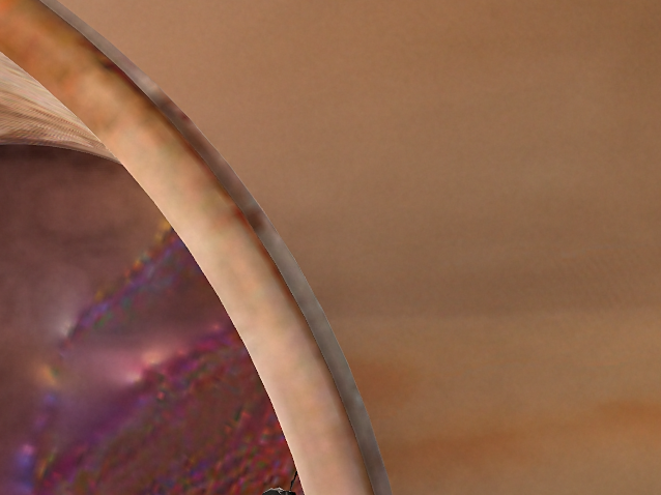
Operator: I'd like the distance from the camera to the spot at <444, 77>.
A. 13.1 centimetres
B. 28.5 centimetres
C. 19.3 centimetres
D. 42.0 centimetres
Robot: B.
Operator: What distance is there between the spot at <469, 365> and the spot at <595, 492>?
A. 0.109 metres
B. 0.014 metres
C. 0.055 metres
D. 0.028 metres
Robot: C.
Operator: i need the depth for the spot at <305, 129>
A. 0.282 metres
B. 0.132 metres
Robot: A.
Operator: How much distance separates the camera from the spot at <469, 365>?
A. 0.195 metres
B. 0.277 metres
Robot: B.
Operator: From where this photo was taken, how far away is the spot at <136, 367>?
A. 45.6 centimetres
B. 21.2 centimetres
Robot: B.
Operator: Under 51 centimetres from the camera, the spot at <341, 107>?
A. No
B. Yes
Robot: B.
